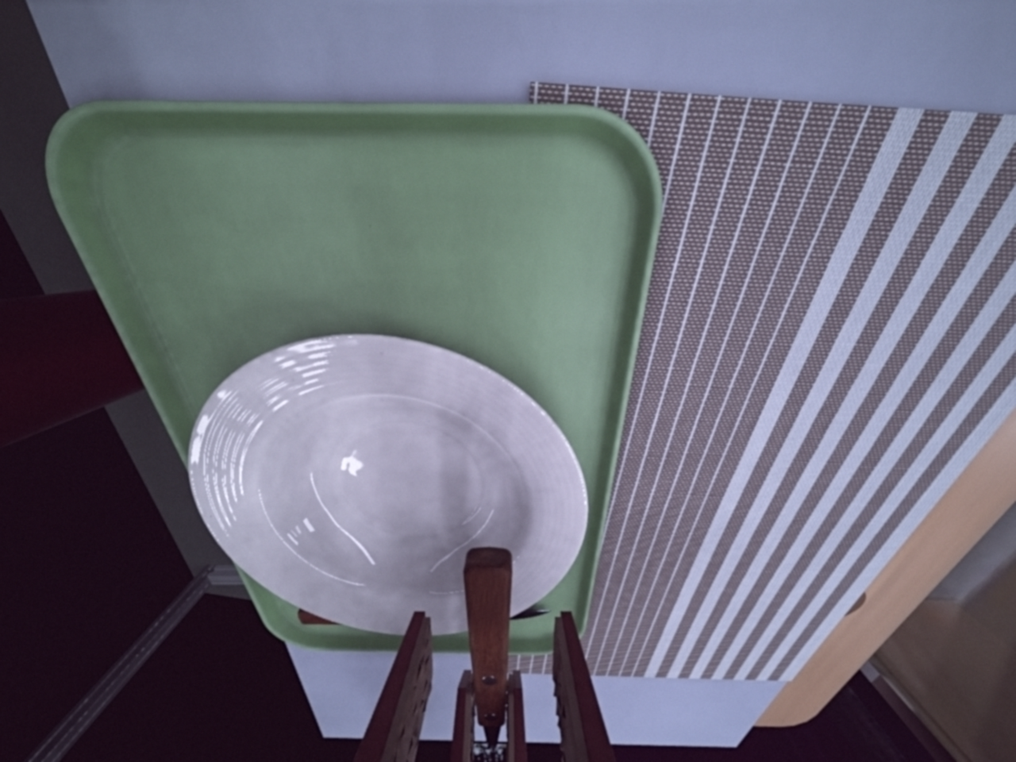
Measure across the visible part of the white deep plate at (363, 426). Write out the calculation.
Physical size ~ 20.9 cm
Edges: (191, 435), (584, 533)
Size in the image = sqrt((584 - 191)**2 + (533 - 435)**2) = 405 px
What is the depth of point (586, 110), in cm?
12.2
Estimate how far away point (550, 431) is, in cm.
15.0
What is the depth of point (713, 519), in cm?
22.8
